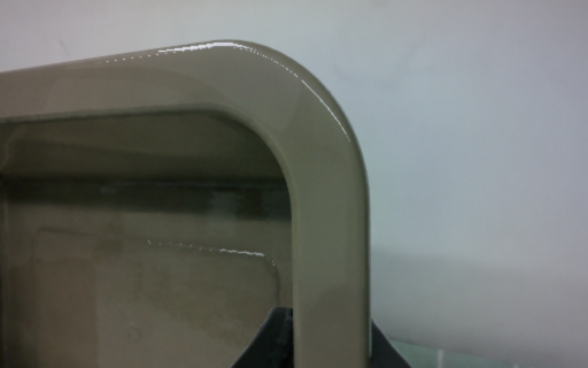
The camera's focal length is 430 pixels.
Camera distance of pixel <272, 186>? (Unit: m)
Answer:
0.183 metres from the camera.
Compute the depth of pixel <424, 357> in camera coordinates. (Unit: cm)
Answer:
30.1 centimetres, roughly.
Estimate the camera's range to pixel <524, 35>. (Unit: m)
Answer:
Somewhere near 0.215 metres.
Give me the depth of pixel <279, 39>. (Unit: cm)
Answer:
26.5 centimetres, roughly.
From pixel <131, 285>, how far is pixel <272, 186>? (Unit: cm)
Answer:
The distance is about 10.1 centimetres.
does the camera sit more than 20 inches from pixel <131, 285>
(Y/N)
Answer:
N
